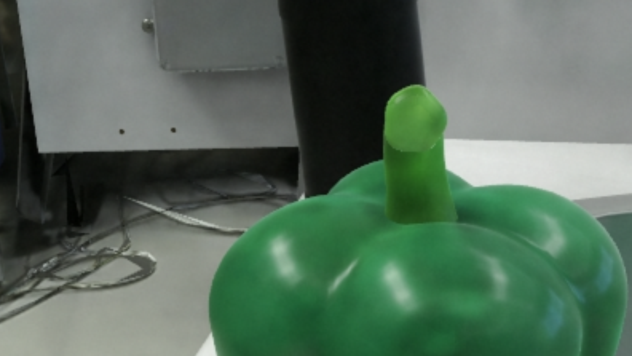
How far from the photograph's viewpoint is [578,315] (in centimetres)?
12.4

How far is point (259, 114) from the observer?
613mm

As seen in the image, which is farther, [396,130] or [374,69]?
[374,69]

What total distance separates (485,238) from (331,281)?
0.060 ft

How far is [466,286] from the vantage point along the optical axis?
11.6 centimetres

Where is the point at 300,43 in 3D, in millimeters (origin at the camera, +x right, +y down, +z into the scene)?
(-3, -30, 242)

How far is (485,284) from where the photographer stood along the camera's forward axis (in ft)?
0.38

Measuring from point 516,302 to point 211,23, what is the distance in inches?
18.41

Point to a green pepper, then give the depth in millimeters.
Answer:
[441, 347], 114 millimeters

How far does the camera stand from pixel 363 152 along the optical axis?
9.68 inches

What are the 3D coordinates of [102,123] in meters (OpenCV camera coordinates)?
(-0.124, -0.032, 0.622)

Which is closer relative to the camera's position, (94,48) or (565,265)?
(565,265)

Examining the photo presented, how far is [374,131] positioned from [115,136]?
1.318ft

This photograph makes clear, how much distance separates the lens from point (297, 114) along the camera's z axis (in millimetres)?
253

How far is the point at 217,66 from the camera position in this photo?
22.65 inches

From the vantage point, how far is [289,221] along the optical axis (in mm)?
131

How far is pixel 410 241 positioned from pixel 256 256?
19 millimetres

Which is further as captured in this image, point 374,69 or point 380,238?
point 374,69
